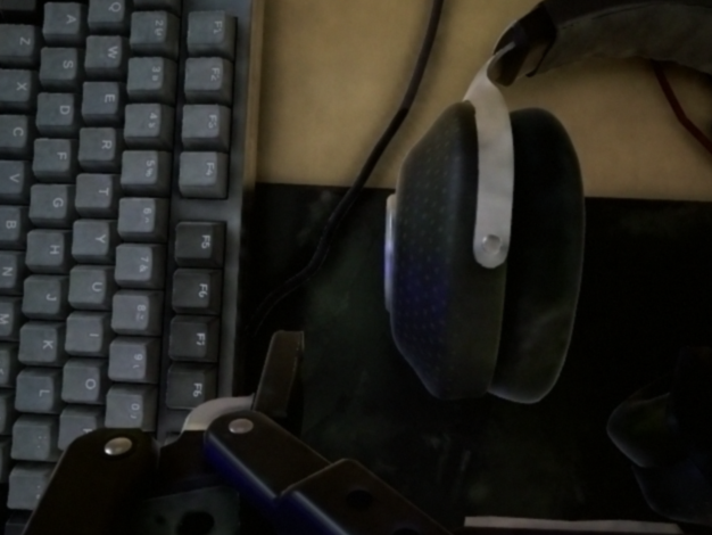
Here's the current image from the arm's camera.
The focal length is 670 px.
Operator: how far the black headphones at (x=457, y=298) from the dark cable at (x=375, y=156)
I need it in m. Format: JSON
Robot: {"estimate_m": 0.114}
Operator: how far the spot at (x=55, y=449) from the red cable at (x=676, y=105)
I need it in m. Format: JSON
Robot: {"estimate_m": 0.303}
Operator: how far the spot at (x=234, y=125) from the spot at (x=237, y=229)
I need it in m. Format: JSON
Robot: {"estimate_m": 0.043}
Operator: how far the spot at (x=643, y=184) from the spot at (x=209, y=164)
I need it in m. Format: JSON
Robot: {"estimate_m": 0.192}
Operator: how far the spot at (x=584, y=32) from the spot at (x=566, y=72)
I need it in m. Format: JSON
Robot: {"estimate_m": 0.046}
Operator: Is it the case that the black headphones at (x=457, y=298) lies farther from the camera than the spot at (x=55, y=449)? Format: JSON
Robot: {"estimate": false}
